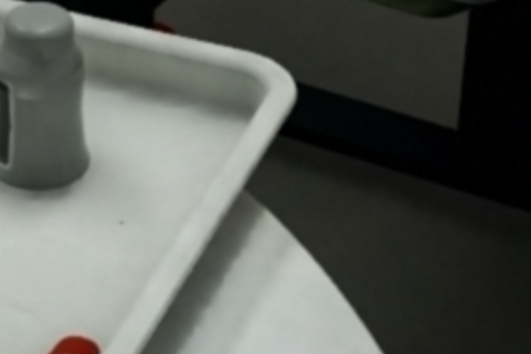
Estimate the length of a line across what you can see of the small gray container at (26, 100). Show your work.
Physical size: about 7.8 cm
Opposite edges: (37, 2), (37, 190)
Size in the image = 190 - 2 = 188 px
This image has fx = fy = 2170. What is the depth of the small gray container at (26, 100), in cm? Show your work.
Distance from the camera = focal length * physical size / size in the image = 2170 * 7.8 / 188 = 90.0 cm
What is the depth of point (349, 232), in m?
2.098
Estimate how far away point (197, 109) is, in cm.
94.0
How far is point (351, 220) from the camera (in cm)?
211.5
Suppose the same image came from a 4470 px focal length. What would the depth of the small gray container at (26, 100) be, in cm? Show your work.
Distance from the camera = focal length * physical size / size in the image = 4470 * 7.8 / 188 = 185.5 cm
